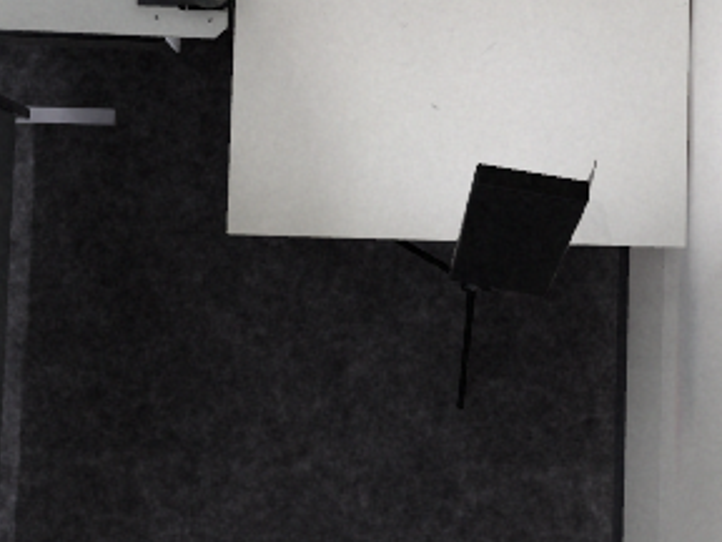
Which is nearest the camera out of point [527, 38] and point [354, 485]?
point [527, 38]
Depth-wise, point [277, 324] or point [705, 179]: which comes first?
point [705, 179]
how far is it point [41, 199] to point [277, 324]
61 cm
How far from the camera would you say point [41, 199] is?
332 cm
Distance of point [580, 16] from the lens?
255 cm
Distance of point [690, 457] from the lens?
250 cm
